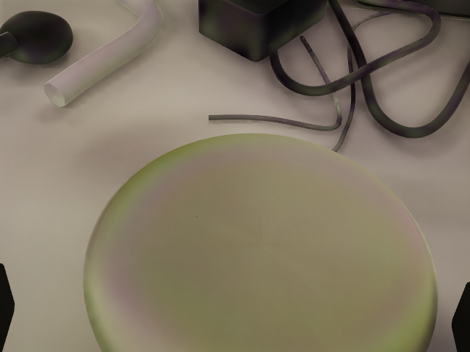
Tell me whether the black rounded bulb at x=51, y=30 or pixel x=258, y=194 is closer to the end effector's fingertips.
pixel x=258, y=194
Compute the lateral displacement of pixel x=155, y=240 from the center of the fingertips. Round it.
2 cm to the left
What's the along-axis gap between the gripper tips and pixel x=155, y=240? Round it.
1 cm
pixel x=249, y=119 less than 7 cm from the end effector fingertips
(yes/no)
no
